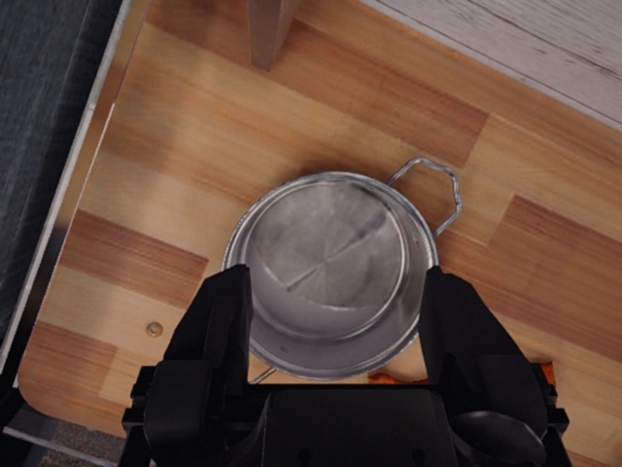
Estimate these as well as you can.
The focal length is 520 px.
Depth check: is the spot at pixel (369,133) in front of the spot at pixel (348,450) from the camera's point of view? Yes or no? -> no
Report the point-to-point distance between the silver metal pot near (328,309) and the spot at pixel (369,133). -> 3.6 in
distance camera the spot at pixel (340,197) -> 10.0 in
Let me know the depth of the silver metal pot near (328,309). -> 10.5 in
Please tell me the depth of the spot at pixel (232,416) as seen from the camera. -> 4.6 in
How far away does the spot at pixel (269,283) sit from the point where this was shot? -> 10.3 in
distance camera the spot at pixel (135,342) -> 10.4 in
